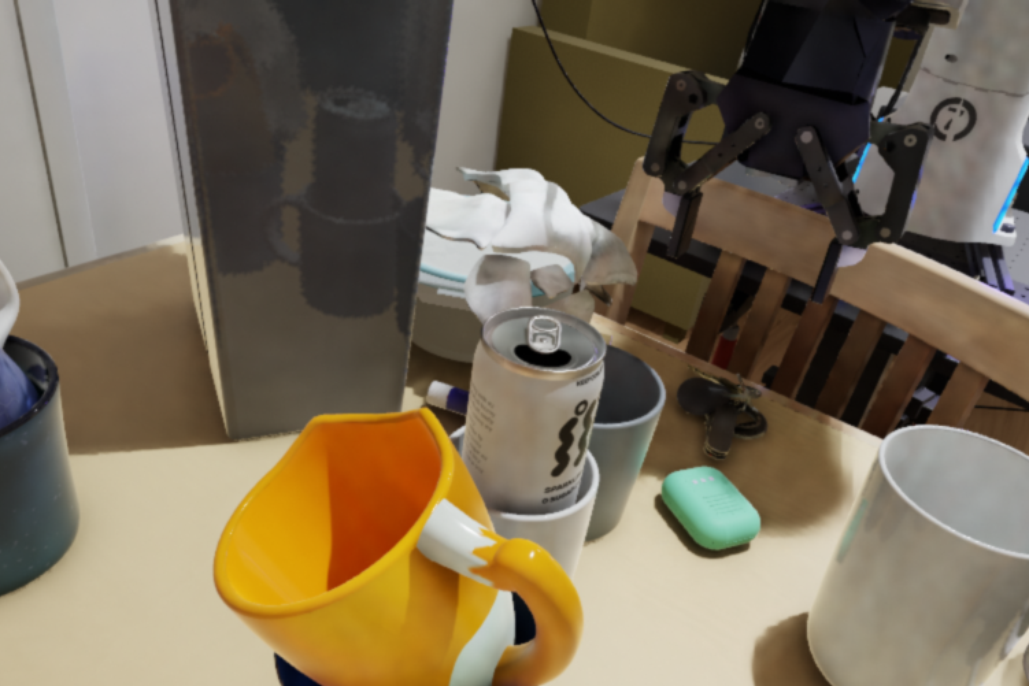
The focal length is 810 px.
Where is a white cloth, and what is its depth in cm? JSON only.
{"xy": [535, 201], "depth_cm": 53.7}
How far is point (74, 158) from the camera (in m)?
1.38
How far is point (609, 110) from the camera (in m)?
2.11
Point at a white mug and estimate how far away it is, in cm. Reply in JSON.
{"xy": [904, 655], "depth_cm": 36.3}
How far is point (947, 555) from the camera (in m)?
0.33
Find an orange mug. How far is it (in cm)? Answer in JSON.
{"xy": [330, 547], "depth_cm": 30.7}
